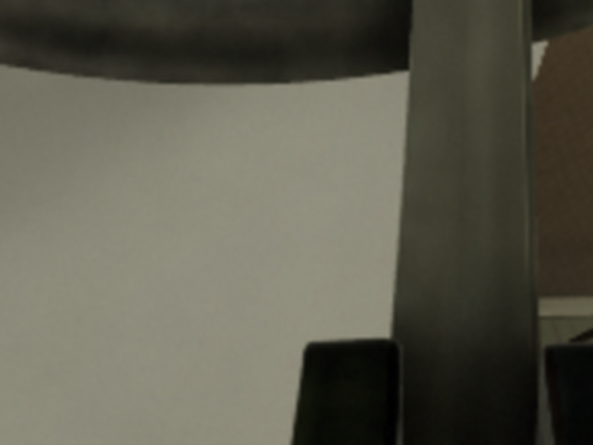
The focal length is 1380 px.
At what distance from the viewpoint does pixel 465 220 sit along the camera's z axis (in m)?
0.103

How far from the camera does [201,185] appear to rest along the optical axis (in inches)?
9.22

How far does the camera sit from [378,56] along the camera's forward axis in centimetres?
11.3

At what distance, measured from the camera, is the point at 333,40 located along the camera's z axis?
0.112 m

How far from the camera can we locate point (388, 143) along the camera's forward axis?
233 millimetres

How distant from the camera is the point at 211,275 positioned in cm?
25.0

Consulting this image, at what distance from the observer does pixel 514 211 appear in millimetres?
103

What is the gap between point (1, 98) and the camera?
0.708 feet

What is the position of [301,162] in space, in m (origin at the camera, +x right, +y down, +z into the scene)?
(0.001, -0.010, 0.234)

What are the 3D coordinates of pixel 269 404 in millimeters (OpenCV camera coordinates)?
(-5, 36, 278)

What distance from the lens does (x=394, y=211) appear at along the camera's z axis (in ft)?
0.804

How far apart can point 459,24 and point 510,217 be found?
0.015 meters

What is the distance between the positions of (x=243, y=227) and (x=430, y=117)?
142 millimetres

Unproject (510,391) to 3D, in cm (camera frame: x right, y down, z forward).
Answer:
(1.7, 1.3, 10.6)
